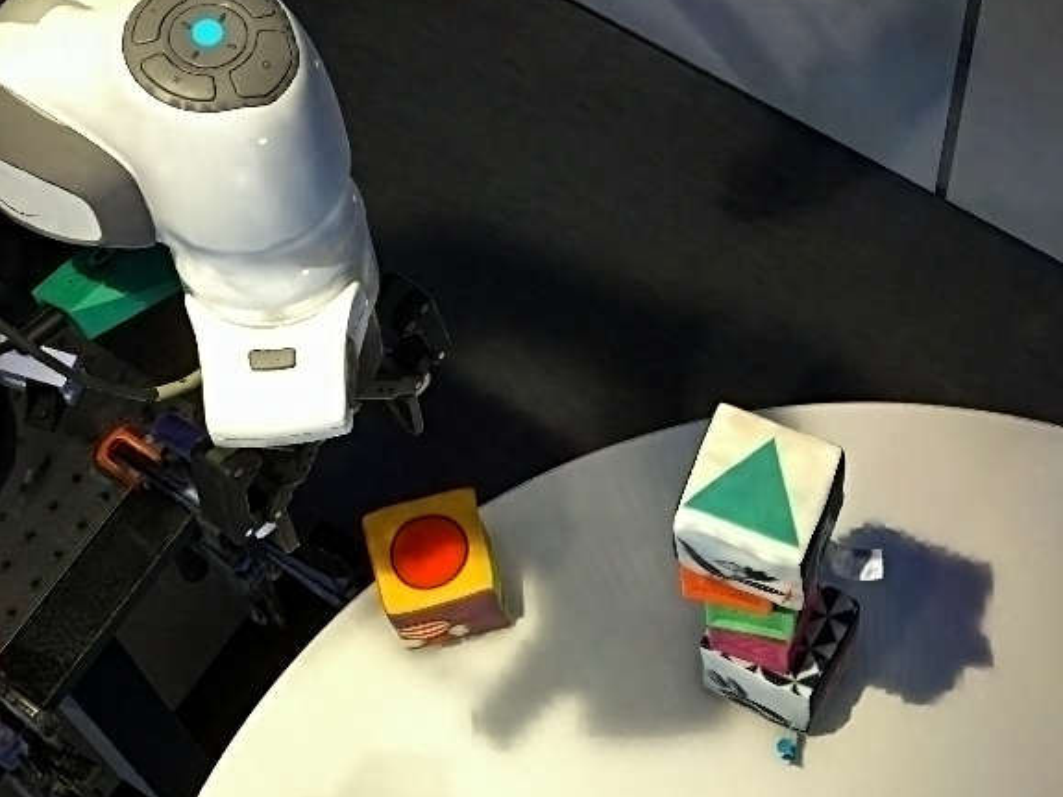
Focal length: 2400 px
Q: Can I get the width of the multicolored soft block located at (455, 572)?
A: Around 0.08 meters
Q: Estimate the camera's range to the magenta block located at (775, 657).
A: Around 1.52 meters
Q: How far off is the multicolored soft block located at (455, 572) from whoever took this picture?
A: Around 1.59 meters
